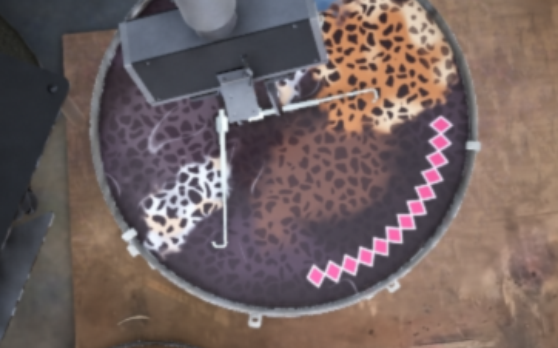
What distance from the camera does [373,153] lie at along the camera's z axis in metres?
1.06

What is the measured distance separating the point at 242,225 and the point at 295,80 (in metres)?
0.17

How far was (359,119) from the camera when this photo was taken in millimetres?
1061

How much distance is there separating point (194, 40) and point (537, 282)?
2.847ft

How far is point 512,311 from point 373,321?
8.07 inches

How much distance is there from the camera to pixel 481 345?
1464mm

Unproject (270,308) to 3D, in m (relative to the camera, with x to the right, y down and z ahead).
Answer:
(-0.009, 0.142, 1.023)

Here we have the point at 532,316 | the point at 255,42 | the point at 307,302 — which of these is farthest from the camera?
the point at 532,316

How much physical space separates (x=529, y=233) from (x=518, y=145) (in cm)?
13.4

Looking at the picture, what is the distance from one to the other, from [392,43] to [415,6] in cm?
4.9

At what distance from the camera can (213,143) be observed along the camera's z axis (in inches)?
41.45

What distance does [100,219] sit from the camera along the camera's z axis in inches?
58.43

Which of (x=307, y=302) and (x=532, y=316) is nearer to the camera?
(x=307, y=302)

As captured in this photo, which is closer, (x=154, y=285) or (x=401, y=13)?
(x=401, y=13)

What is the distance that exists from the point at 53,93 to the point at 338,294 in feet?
1.43

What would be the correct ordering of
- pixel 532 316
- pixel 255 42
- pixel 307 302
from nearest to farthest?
pixel 255 42, pixel 307 302, pixel 532 316

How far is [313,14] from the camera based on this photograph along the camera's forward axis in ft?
2.55

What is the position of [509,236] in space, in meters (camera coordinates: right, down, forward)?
(0.345, 0.094, 1.488)

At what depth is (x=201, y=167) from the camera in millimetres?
1048

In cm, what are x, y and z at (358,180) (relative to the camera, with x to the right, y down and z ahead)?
(8.5, 0.8, 105.0)

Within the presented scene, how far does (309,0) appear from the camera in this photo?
0.78m

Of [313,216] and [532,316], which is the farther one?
[532,316]

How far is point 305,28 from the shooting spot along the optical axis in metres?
0.79
